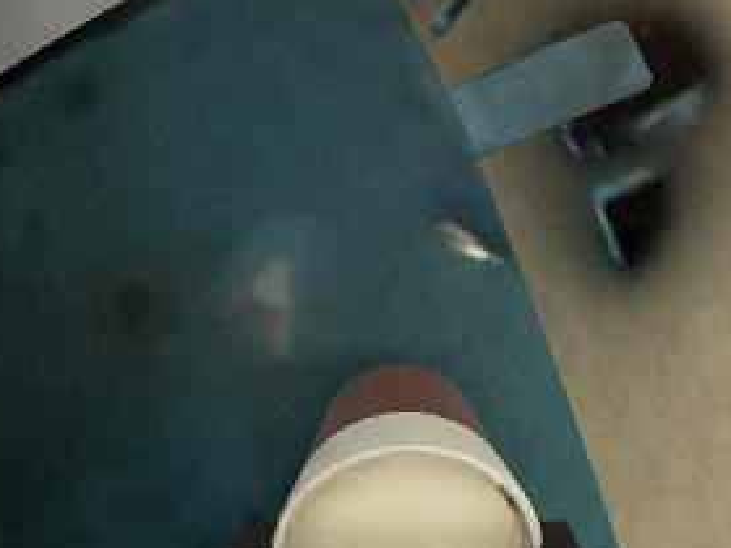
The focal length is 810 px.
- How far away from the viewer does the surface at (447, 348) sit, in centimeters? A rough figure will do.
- approx. 26 centimeters
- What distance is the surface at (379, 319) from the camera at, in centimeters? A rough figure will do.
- approx. 25 centimeters
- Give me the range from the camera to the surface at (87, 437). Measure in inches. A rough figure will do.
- approx. 10 inches
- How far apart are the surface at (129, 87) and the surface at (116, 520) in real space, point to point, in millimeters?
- approx. 152 millimeters
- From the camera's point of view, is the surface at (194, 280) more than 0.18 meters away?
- yes
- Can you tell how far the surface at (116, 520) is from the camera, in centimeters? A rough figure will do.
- approx. 27 centimeters
